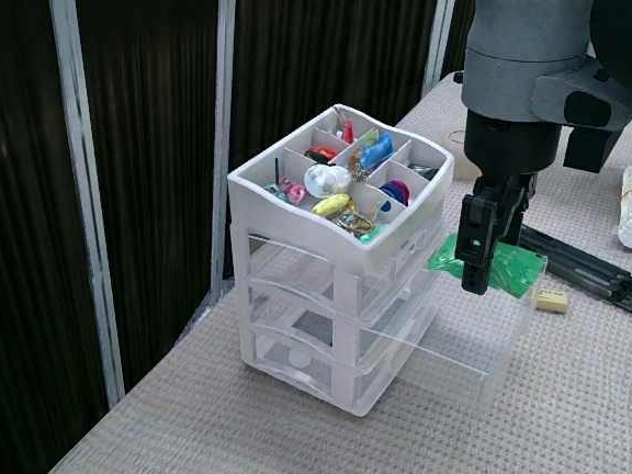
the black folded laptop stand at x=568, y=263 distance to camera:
84.0 cm.
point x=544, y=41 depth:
43.9 cm.
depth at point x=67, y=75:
93.0 cm.
